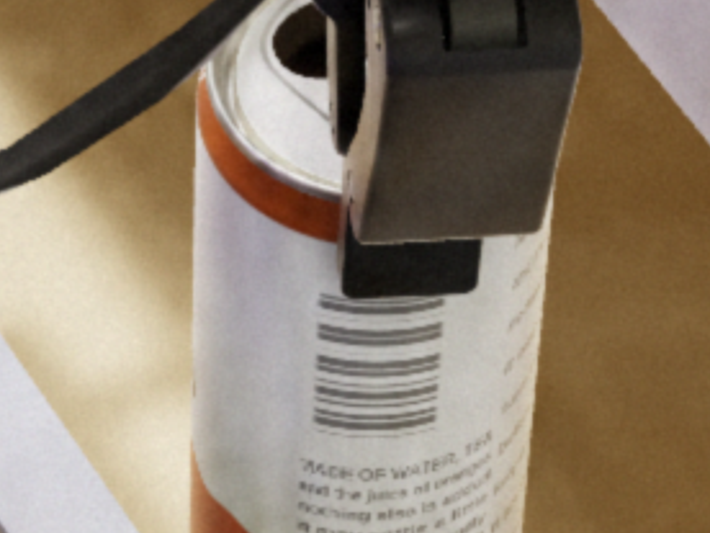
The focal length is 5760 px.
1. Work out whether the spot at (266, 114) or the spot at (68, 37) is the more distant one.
spot at (68, 37)
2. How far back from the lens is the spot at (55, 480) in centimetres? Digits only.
95.4
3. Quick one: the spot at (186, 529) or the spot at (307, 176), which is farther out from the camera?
spot at (186, 529)
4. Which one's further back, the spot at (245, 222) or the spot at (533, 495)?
spot at (533, 495)
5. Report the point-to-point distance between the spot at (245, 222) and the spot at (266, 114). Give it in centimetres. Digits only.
1.7
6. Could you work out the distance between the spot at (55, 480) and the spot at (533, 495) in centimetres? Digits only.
33.6
